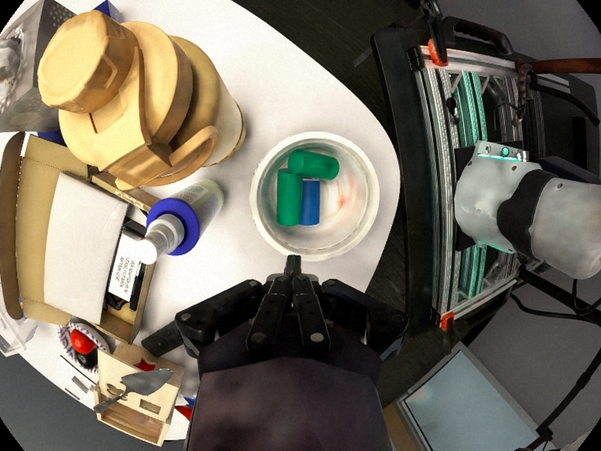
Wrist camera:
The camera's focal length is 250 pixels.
What's the range from the camera to the blue block seen at [310, 189]?
=> About 11.8 inches
What's the range from the camera to the green block seen at [287, 193]?
=> About 11.2 inches
What's the range from the camera to the white rectangular slab seen at [87, 239]?
=> About 9.8 inches
